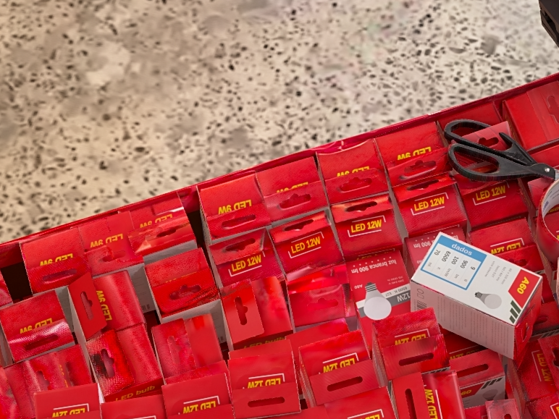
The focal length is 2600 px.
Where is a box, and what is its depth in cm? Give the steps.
Position in the image: (471, 289)
Endpoints: (417, 268), (535, 321)
Apparent size = √((535 − 417)² + (321 − 268)²) = 129 px
Physical size ≈ 11.7 cm
Depth = focal length × physical size ÷ apparent size = 2600 × 11.7 ÷ 129 = 235.8 cm
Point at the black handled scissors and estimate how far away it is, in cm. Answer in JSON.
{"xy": [526, 165], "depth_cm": 247.7}
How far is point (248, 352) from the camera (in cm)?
241.2
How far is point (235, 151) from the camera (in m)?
3.617
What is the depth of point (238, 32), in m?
3.711
